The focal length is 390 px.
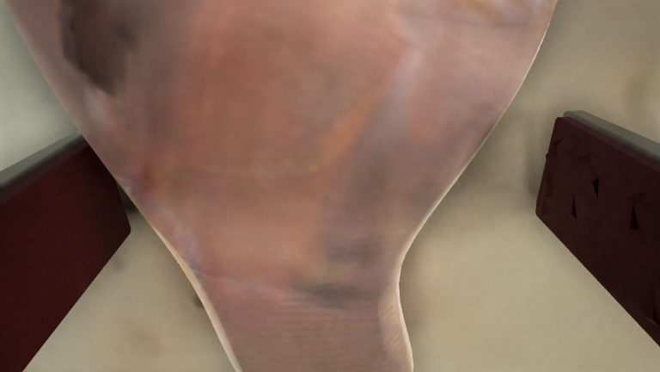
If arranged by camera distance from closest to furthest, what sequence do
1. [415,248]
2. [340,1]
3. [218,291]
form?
[340,1], [218,291], [415,248]

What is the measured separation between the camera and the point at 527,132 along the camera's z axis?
0.275 ft

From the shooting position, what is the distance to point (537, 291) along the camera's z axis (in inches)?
3.68

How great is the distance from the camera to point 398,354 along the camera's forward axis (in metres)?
0.073

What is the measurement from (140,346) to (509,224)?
92 mm

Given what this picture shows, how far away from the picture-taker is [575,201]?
0.069 meters

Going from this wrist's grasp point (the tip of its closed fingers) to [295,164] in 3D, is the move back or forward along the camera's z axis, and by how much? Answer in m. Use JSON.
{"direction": "back", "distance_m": 0.028}

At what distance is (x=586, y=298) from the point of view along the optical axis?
94 mm

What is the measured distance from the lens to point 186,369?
9.8cm

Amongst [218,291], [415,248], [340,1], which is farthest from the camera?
[415,248]

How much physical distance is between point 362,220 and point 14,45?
0.254 ft

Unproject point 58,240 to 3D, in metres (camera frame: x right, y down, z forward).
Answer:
(-0.042, 0.008, 0.061)

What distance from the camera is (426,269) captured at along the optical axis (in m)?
0.092

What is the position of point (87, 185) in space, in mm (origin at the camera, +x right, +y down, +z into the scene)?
(-43, 0, 69)

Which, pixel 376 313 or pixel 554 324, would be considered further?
pixel 554 324

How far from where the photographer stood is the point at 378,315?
0.068m

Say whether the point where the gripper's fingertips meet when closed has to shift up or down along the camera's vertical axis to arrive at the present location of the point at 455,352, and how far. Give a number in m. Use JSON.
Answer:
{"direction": "down", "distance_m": 0.043}

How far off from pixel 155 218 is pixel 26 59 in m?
0.047

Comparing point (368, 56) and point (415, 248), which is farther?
point (415, 248)

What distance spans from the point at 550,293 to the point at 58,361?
4.74 inches

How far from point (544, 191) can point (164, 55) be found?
0.236ft

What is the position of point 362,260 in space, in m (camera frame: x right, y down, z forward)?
(0.005, 0.012, 0.064)

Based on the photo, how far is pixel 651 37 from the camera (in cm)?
7.9

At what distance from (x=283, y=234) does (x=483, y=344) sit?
66 mm

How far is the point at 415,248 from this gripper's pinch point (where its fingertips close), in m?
0.028

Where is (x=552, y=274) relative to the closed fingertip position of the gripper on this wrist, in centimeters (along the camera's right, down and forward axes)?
(5.2, 2.2, 1.3)
